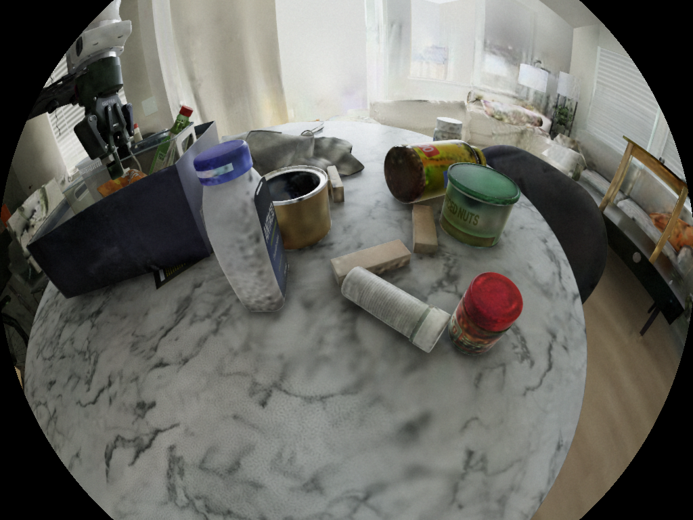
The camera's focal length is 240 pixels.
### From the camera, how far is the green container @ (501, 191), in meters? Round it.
0.21 m

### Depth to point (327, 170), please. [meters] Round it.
0.34 m

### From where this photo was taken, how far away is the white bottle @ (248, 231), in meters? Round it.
0.14 m

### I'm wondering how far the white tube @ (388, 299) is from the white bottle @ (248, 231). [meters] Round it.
0.11 m

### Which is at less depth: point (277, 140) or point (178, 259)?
point (178, 259)

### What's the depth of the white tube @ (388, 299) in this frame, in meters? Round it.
0.17 m

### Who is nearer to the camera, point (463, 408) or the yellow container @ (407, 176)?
point (463, 408)

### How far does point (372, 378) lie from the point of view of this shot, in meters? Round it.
0.16 m

